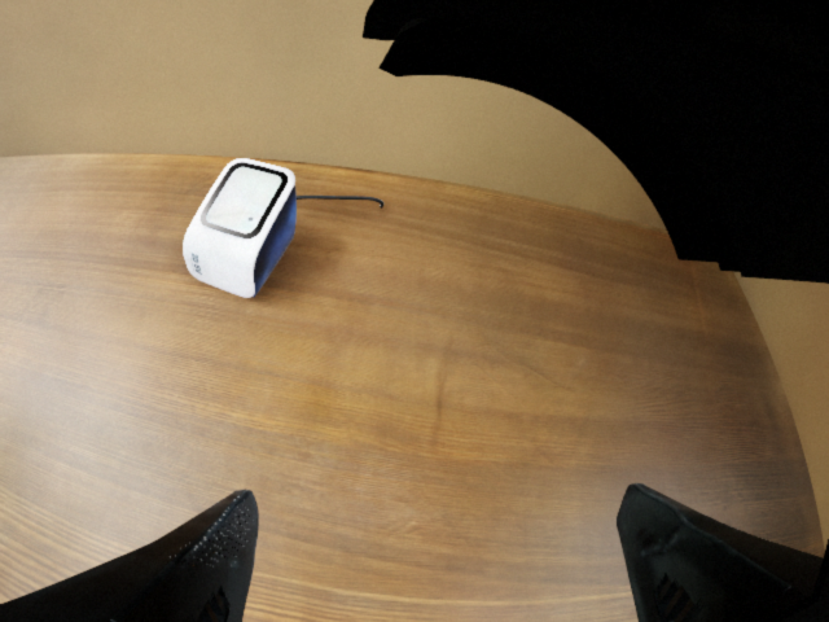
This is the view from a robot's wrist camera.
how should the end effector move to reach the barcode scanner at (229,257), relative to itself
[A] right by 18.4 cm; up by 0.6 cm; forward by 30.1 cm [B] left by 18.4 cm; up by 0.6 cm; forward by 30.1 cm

B

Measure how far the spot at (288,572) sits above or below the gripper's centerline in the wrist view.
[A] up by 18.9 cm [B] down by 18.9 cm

B

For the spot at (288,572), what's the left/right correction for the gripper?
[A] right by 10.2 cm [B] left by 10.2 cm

B

